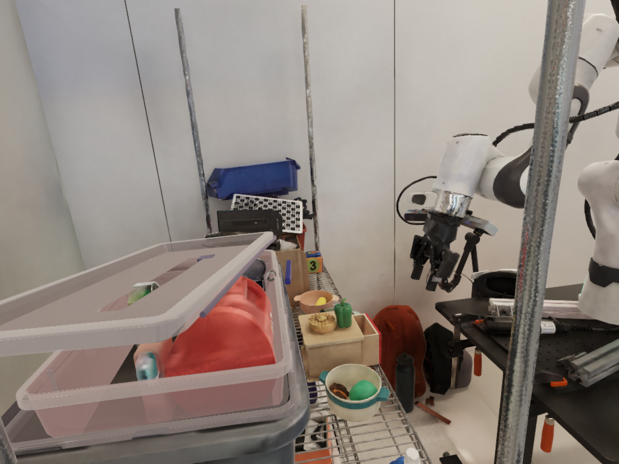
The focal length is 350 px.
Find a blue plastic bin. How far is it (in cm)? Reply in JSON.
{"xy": [274, 180], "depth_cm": 153.4}
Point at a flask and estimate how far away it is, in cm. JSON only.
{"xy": [401, 376], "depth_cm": 163.6}
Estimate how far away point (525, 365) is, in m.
0.349
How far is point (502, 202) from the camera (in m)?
0.706
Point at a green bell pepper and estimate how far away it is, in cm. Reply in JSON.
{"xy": [346, 310], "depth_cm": 88.6}
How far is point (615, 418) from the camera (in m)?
0.675
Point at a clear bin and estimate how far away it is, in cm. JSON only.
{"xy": [25, 425], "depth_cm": 43.5}
